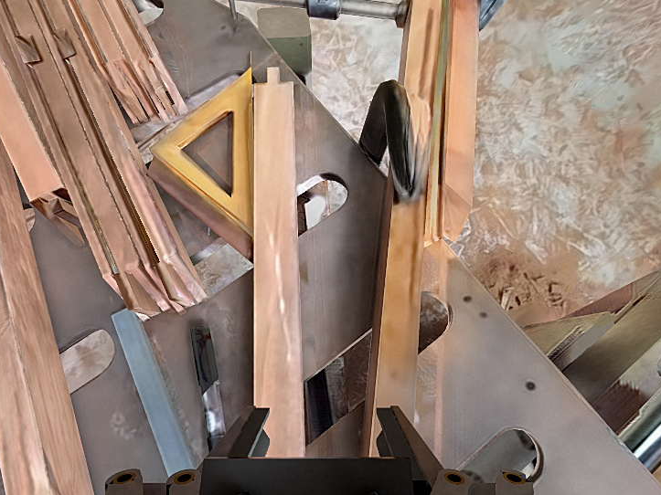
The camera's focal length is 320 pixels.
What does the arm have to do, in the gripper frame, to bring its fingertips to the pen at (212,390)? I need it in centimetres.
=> 8.8 centimetres left, 1.1 centimetres down, 7.9 centimetres forward
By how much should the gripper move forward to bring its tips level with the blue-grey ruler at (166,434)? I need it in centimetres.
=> 7.8 centimetres
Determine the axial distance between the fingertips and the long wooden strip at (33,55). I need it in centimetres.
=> 14.3 centimetres
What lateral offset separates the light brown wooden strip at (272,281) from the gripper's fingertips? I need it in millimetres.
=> 41 millimetres left
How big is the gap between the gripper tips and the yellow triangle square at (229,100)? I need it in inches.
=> 12.1 inches
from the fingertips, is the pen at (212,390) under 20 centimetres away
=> yes
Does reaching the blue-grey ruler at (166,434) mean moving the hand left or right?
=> left
